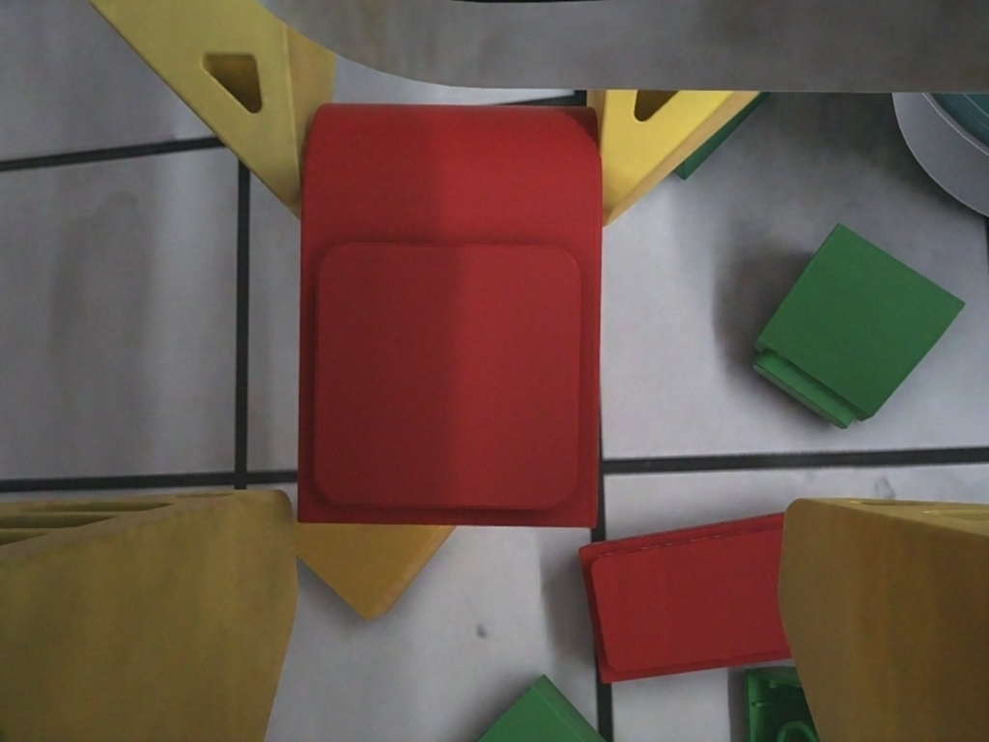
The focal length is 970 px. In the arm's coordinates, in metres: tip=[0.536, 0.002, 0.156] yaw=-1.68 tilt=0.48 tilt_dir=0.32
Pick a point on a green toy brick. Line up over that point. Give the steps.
Green toy brick: pixel (834, 330)
Going straight down, the gripper lands at: (637, 518)
Gap right in the picture ≈ 0.048 m
Gap up in the picture ≈ 0.042 m
Picture right, in the arm's axes = (cos(yaw), sin(yaw)) = (cos(-1.68), sin(-1.68)) = (-0.109, -0.994)
Picture up, in the arm's axes = (-sin(yaw), cos(yaw)) = (0.994, -0.109)
Move = gap right × picture right + gap up × picture up = 0.048 × (-0.109, -0.994) + 0.042 × (0.994, -0.109) = (0.037, -0.052) m
Goal = tip + move = (0.536, 0.002) + (0.037, -0.052) = (0.573, -0.050) m
Length of the move = √(0.037² + (-0.052)²) = 0.064 m
Lined up before the move (within 0.02 m)? 0.064 ≥ 0.02, so no
